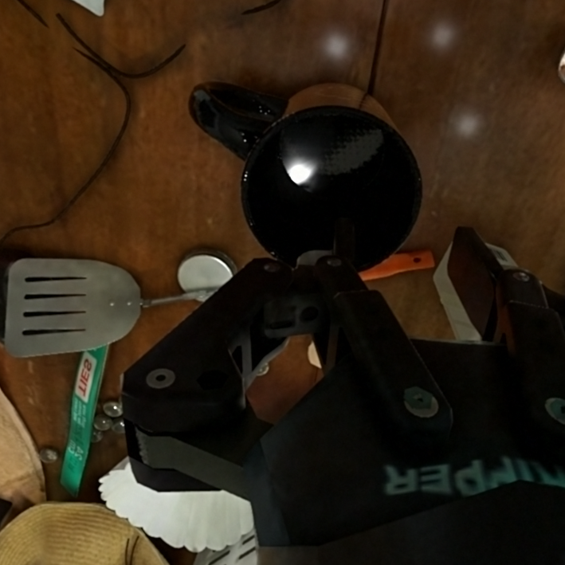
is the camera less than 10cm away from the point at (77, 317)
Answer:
No.
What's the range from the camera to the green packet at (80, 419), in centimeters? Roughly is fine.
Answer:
41cm.
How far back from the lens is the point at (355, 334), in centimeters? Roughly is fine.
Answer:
9cm.
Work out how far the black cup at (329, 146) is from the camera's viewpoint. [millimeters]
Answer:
259mm.
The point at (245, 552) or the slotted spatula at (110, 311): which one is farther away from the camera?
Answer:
The point at (245, 552).
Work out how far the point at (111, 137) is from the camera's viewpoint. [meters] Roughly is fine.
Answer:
0.28m.
